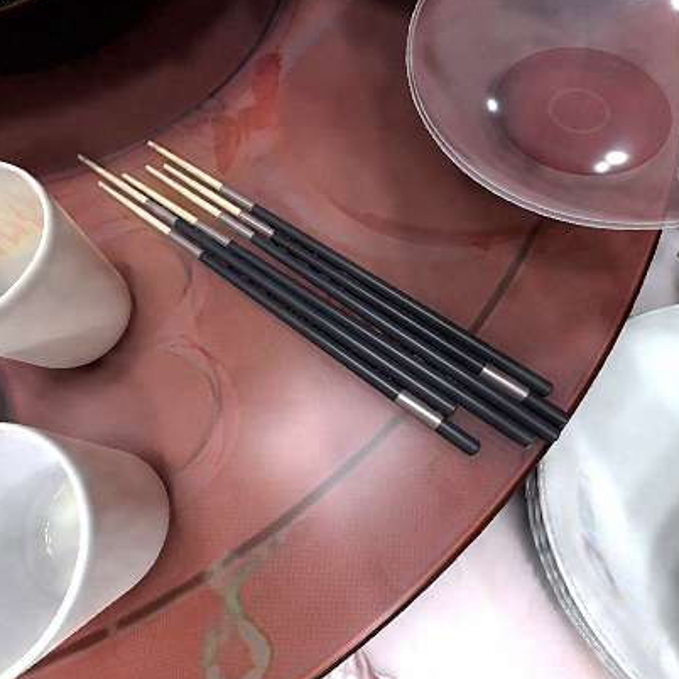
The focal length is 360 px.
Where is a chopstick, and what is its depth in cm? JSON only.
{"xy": [494, 416], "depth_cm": 16.1}
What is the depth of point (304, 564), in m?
0.16
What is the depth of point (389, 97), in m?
0.23
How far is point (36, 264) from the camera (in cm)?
12.4
